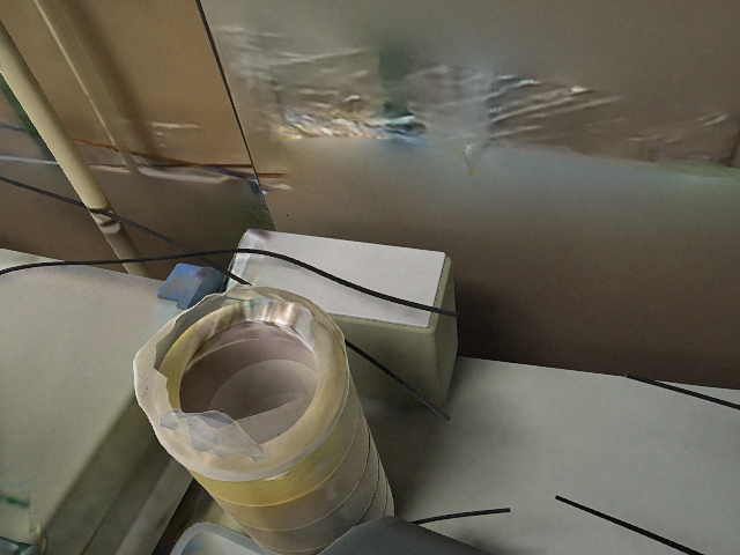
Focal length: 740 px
estimated depth of point (350, 286):
48 centimeters
point (345, 185) camera range:
60 centimeters
point (616, 288) camera depth:
63 centimeters
closest to lens, point (360, 19) or point (199, 177):
point (360, 19)
point (327, 311) camera depth:
53 centimeters
measured distance point (345, 185) to point (350, 286):
15 centimeters
